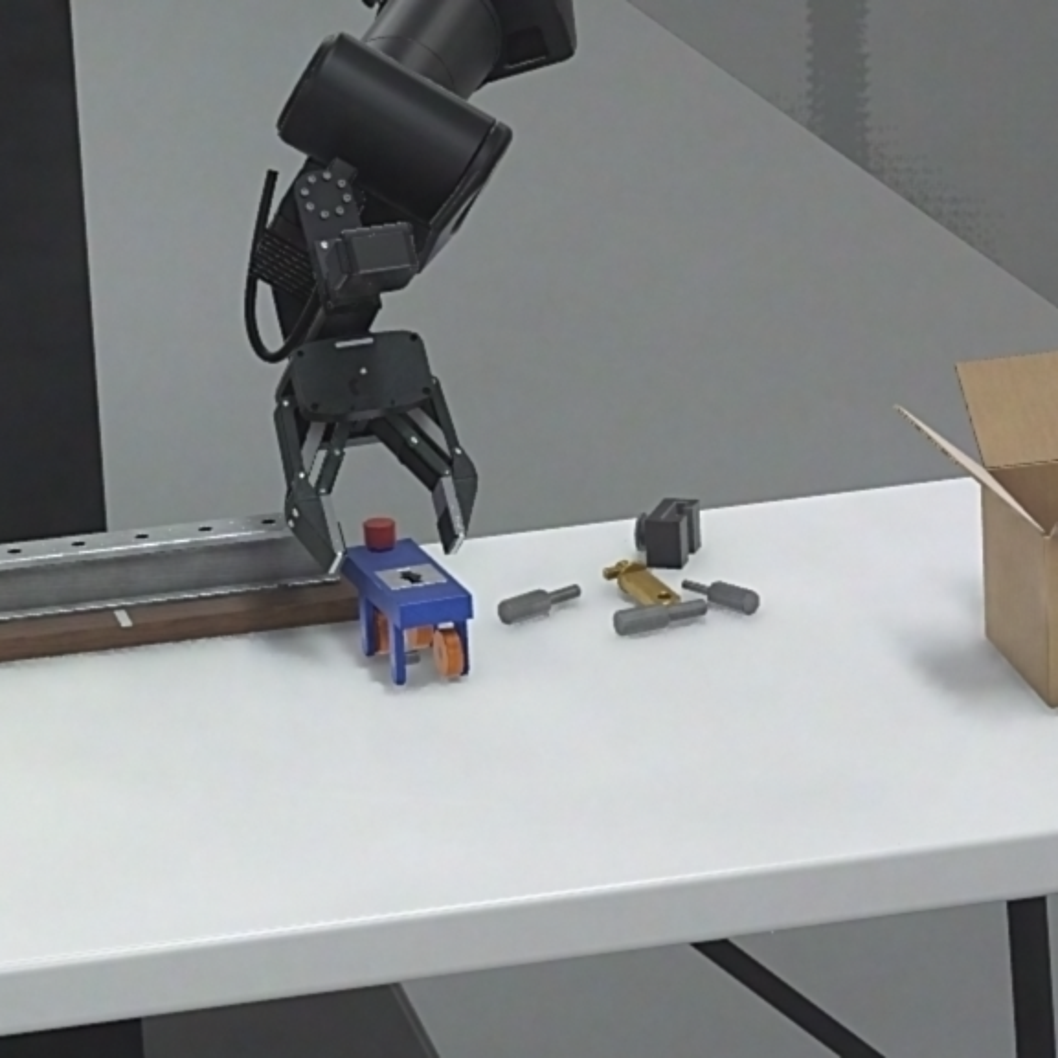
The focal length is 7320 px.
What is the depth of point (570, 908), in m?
3.864
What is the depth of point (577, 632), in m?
4.257
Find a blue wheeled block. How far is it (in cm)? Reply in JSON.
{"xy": [397, 592], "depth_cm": 417.8}
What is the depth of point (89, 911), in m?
3.878
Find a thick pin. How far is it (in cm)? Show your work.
Location: (671, 612)
Endpoints: (613, 624), (707, 605)
Size in the image = √((707 - 613)² + (624 - 605)²) = 96 px
Physical size ≈ 5.8 cm
Depth = focal length × physical size / size in the image = 7320 × 5.8 / 96 = 442.2 cm
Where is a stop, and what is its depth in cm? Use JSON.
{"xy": [676, 544], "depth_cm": 434.7}
